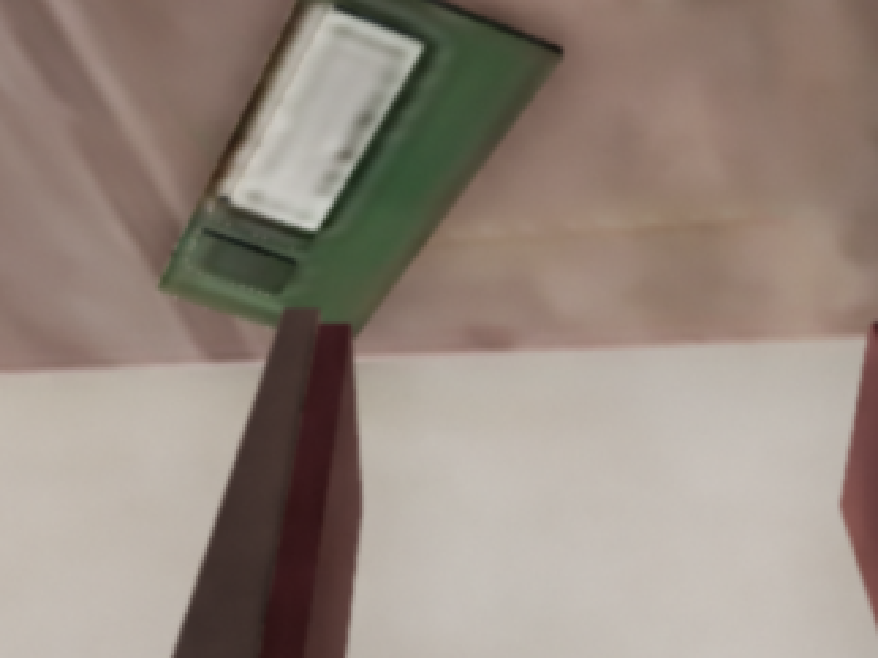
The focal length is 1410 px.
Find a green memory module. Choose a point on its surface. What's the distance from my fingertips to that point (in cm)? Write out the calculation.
Where the fingertips would meet: pixel (605, 416), depth ≈ 13.7 cm
Green memory module: pixel (305, 224), depth ≈ 18.6 cm
Ahead = object depth − fingertip depth = 18.6 − 13.7 = 4.9 cm
Right of the fingertips ≈ -3.6 cm
Down from the fingertips ≈ -1.8 cm
Total distance = √(ahead² + right² + down²) = √(4.9² + (-3.6)² + (-1.8)²) = 6.3 cm
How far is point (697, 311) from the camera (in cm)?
19.6
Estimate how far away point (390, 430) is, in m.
0.205
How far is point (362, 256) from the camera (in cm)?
19.2
